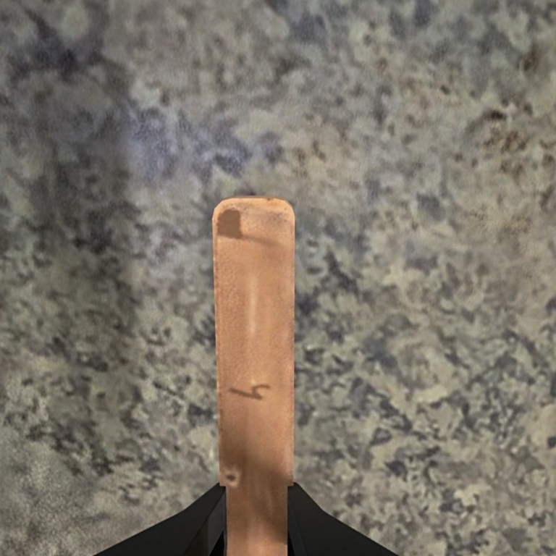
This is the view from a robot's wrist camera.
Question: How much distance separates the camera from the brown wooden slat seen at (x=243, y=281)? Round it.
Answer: approximately 16 centimeters

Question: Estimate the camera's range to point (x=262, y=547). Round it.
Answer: approximately 18 centimeters

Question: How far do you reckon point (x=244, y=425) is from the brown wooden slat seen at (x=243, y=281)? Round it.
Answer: approximately 4 centimeters

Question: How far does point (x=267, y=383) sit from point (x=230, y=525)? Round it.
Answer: approximately 4 centimeters

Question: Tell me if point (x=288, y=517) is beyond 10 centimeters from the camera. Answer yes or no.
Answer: yes

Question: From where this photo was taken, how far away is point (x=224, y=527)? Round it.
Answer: approximately 17 centimeters

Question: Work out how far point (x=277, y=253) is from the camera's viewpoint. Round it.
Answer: approximately 16 centimeters

